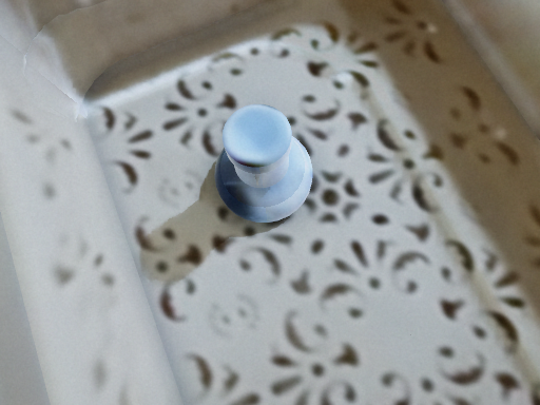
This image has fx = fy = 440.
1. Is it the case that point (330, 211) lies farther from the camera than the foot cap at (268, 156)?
Yes
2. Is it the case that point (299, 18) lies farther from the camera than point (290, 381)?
Yes
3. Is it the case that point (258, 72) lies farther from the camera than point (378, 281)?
Yes
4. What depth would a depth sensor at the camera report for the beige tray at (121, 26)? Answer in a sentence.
I'd estimate 154 millimeters.
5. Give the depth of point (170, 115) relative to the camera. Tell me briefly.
163 millimeters, roughly.
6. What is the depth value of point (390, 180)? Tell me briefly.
151 millimeters, roughly.
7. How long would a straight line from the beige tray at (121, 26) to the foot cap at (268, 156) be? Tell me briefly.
Straight line: 80 millimeters.
